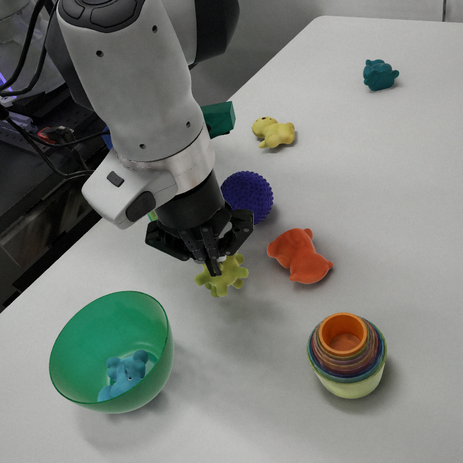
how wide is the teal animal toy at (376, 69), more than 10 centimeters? No.
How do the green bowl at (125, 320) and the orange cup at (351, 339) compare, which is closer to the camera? Of the green bowl at (125, 320) and the orange cup at (351, 339), the shallower in depth is the orange cup.
